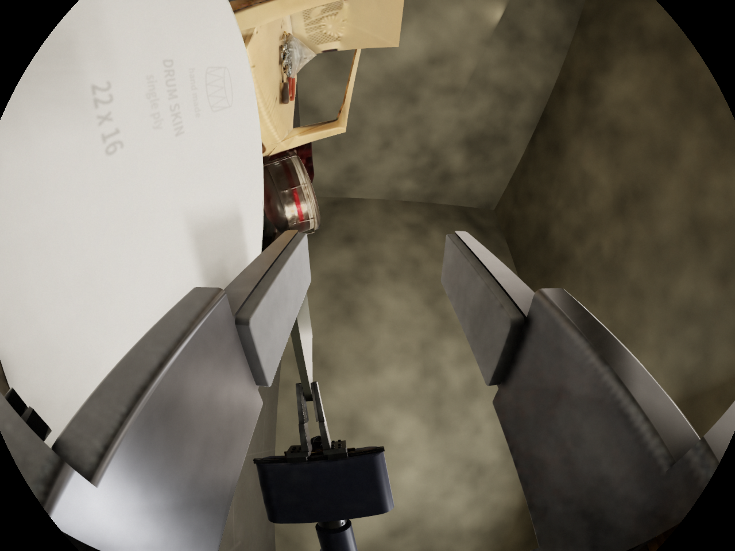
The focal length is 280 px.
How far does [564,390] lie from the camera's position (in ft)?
0.096

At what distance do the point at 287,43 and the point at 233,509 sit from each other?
2123 millimetres

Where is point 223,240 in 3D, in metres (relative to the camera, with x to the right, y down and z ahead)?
(-0.188, -0.045, 0.324)

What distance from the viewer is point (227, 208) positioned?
333 millimetres

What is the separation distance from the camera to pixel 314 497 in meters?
0.241

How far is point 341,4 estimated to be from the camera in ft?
1.917

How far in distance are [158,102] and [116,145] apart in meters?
0.070

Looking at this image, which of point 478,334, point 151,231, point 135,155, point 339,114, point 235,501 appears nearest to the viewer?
point 478,334

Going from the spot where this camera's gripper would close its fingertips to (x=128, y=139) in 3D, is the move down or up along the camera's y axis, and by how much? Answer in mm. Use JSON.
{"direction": "up", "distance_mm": 99}

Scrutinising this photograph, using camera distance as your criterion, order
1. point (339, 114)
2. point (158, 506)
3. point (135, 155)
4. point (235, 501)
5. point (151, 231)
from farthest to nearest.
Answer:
point (235, 501), point (339, 114), point (151, 231), point (135, 155), point (158, 506)

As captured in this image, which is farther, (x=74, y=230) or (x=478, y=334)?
(x=74, y=230)

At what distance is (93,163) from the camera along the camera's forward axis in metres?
0.107

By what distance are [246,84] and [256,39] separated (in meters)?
0.265

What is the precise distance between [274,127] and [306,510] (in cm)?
92.0

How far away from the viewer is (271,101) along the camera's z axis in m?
0.648

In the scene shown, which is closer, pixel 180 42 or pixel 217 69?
pixel 180 42

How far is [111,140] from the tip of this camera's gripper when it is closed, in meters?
0.210

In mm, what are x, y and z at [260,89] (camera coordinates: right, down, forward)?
(-275, -481, 560)

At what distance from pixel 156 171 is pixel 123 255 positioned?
0.083 meters

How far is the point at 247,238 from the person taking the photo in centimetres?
40.5

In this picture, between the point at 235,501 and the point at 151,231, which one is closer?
the point at 151,231

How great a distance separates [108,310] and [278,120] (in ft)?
2.638

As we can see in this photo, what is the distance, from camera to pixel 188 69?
0.616 feet

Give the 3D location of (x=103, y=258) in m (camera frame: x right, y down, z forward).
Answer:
(-0.181, -0.012, 0.126)

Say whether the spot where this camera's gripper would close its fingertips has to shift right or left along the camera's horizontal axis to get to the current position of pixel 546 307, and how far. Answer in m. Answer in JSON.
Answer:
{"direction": "right", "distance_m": 0.025}

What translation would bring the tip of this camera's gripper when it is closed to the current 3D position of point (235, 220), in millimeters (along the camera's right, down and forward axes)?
(-193, -74, 271)

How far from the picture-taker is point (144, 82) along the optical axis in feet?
0.440
